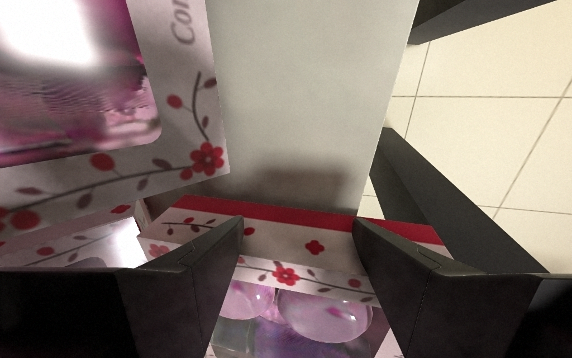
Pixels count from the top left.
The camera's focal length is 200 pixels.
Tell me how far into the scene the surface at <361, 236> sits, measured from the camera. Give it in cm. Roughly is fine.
10 centimetres.

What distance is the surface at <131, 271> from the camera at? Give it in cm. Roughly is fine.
4 centimetres.

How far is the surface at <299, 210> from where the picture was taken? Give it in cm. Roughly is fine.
13 centimetres.

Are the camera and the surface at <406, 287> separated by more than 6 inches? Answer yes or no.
No.

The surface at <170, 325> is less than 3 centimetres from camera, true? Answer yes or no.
No.

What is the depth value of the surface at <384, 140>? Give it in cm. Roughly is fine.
86 centimetres.

